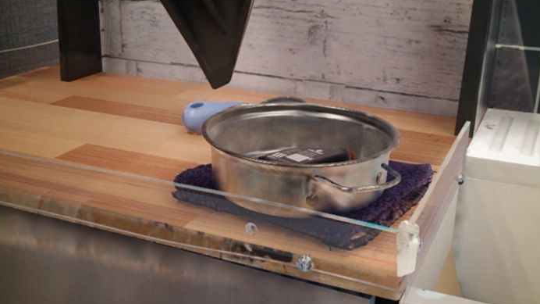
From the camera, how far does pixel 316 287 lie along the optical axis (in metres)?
0.292

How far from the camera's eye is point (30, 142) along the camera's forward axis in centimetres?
41.3

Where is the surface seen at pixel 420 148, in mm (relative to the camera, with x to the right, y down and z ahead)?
(94, -2, 415)

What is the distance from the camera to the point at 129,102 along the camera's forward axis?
50.1cm

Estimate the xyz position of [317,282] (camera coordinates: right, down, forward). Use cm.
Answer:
(2.1, 5.7, 29.4)

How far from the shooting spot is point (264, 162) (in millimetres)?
284

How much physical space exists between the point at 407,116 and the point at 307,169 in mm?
215

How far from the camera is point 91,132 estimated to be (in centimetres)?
43.4

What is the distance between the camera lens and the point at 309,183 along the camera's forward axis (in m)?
0.289

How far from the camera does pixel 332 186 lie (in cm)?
27.6

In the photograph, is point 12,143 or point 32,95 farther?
point 32,95

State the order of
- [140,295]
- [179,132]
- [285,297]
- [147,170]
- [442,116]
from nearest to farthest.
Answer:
[285,297]
[140,295]
[147,170]
[179,132]
[442,116]

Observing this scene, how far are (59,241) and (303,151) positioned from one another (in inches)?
5.50

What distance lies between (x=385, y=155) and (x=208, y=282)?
0.103 metres

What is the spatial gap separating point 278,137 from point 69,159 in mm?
122

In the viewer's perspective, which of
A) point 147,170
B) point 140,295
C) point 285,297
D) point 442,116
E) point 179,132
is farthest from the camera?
point 442,116

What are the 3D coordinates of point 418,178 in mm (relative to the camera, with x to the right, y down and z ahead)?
(75, 13, 340)

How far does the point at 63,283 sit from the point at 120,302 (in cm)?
3.8

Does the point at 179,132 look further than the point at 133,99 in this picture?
No

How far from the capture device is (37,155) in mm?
391

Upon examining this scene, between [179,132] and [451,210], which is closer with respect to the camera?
[451,210]

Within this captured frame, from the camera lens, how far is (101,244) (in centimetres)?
34.3

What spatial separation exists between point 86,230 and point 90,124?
0.122 meters
